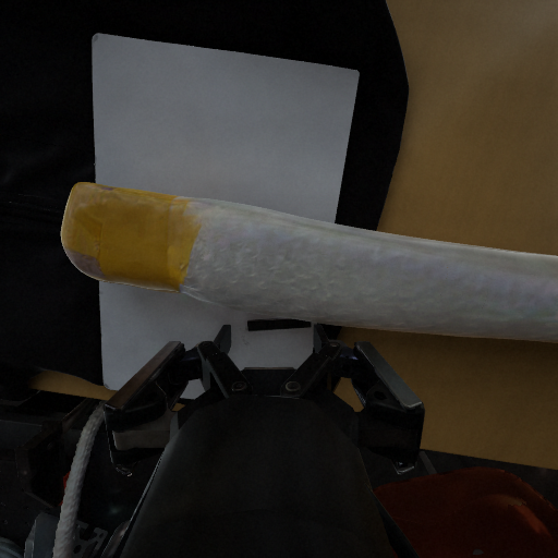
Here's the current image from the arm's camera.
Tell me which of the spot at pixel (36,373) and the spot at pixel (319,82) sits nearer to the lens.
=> The spot at pixel (319,82)
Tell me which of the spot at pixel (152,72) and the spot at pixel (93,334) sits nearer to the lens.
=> The spot at pixel (152,72)
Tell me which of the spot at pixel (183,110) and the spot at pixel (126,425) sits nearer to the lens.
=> The spot at pixel (126,425)
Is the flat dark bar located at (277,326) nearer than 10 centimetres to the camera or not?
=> No
